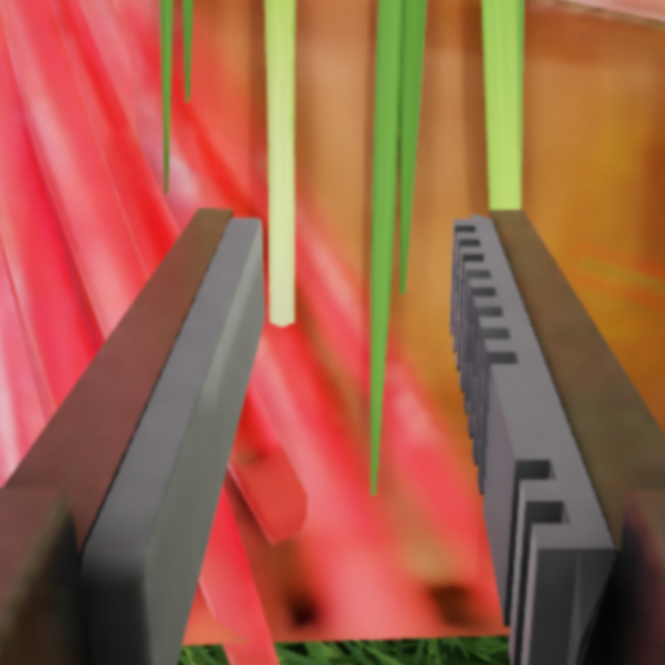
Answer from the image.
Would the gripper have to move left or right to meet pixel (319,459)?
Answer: left
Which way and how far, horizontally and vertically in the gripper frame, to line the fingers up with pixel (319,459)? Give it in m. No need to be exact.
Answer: left 0.01m and down 0.09m
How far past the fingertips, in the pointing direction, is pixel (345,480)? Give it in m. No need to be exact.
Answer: 0.10m
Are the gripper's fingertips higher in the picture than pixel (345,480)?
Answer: yes
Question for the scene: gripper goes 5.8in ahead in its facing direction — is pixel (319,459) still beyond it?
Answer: no
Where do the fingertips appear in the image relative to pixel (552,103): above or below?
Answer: below
